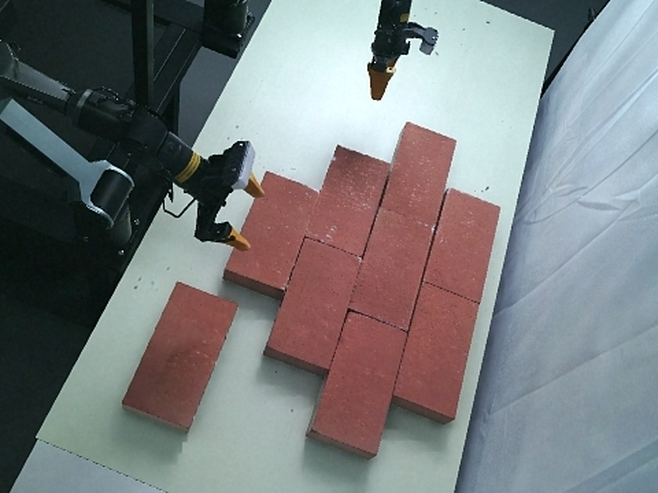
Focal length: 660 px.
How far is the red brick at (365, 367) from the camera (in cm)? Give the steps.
Physical size ≈ 24.0 cm
Edge pixels: (339, 449), (380, 322)
Apparent size = √((380 − 339)² + (449 − 322)²) = 133 px
Distance = focal length × physical size ÷ apparent size = 660 × 24.0 ÷ 133 = 119.1 cm
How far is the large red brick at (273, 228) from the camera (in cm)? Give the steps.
Physical size ≈ 24.2 cm
Edge pixels: (250, 290), (292, 180)
Apparent size = √((292 − 250)² + (290 − 180)²) = 118 px
Distance = focal length × physical size ÷ apparent size = 660 × 24.2 ÷ 118 = 135.4 cm
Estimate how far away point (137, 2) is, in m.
1.093
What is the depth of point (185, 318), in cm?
115.6
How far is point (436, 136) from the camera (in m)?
1.435
